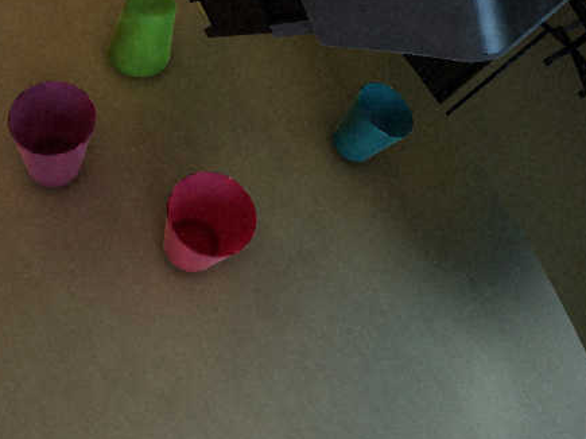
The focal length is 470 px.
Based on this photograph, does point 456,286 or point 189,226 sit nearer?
point 189,226

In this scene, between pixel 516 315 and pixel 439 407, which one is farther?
pixel 516 315

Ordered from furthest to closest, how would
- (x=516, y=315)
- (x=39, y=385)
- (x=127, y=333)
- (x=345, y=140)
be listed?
(x=516, y=315) → (x=345, y=140) → (x=127, y=333) → (x=39, y=385)

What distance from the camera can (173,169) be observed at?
46.8 cm

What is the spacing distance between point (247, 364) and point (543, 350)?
459 mm

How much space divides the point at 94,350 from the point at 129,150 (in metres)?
0.20

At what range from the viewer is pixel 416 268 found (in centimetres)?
55.5

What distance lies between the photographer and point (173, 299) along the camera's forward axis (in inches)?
16.43

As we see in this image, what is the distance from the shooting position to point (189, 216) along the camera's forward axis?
0.44 meters

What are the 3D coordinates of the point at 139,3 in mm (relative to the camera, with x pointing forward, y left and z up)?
(427, 157, 223)

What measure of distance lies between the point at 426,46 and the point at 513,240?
57.3 centimetres

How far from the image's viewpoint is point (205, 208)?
0.43m

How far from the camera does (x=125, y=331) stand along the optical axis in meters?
0.39

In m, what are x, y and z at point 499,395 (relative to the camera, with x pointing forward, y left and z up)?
(0.540, -0.271, -0.228)

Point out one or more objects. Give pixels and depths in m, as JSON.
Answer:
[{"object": "pinkish-red plastic cup", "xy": [191, 230], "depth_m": 0.448}, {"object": "teal plastic cup", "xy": [365, 123], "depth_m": 0.500}, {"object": "green plastic cup", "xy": [150, 49], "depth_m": 0.460}, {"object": "purple plastic cup", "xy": [57, 151], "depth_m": 0.416}]

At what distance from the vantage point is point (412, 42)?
0.18 metres

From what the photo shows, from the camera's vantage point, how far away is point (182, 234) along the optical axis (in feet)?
1.45

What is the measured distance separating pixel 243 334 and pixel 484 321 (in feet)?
1.09
